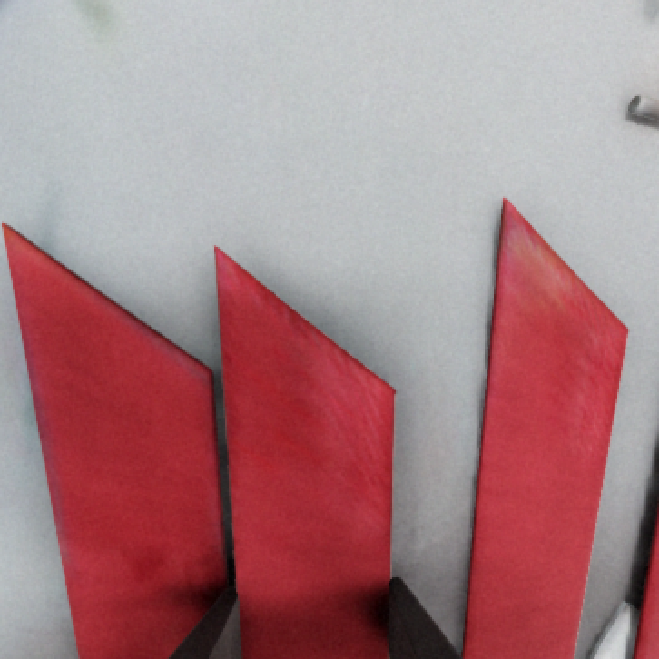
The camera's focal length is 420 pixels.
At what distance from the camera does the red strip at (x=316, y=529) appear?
Roughly 8.7 cm.
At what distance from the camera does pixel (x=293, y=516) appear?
Roughly 8.6 cm.
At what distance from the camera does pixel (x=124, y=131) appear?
Roughly 7.5 cm.
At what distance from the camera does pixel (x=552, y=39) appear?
Roughly 7.6 cm.
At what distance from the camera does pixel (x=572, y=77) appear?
Roughly 7.8 cm.
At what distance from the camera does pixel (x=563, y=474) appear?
Roughly 9.7 cm.
